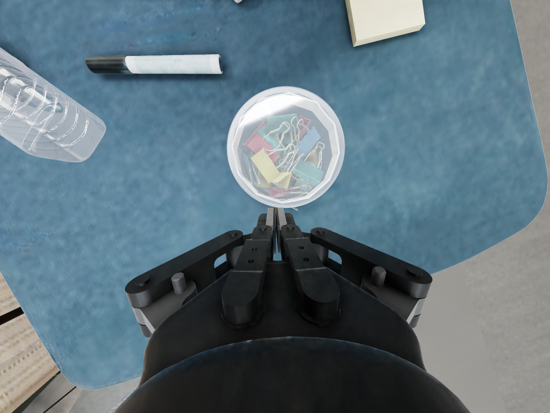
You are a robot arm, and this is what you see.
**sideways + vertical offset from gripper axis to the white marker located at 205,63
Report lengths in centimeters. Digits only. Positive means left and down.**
+7.4, -14.1

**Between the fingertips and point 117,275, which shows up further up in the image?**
the fingertips

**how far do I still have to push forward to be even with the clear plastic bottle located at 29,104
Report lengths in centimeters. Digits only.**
4.3

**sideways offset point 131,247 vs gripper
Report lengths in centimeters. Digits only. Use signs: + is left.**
+18.4

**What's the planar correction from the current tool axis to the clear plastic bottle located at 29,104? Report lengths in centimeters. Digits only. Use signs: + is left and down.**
+21.5, -9.4

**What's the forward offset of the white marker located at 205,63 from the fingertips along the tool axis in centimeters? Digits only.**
9.6

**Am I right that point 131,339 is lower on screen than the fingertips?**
yes

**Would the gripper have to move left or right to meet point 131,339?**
left

